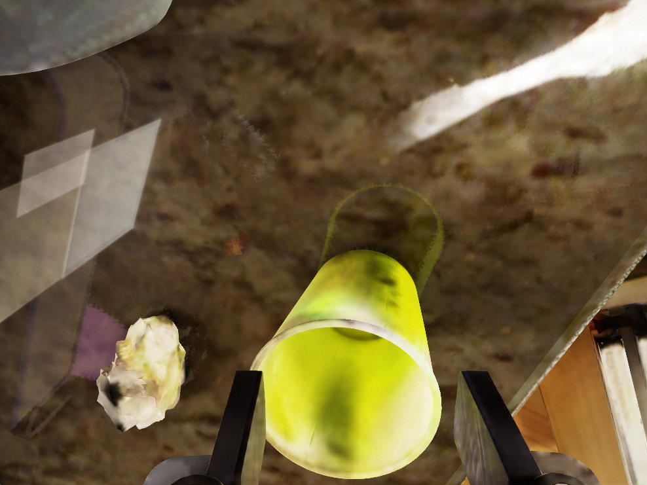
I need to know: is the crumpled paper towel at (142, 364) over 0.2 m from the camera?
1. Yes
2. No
1
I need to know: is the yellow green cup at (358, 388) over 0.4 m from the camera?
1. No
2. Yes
1
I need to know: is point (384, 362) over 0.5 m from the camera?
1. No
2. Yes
1
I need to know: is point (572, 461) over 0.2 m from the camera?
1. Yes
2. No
2
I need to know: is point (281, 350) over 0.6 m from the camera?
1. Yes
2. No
2
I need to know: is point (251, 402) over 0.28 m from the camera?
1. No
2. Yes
1
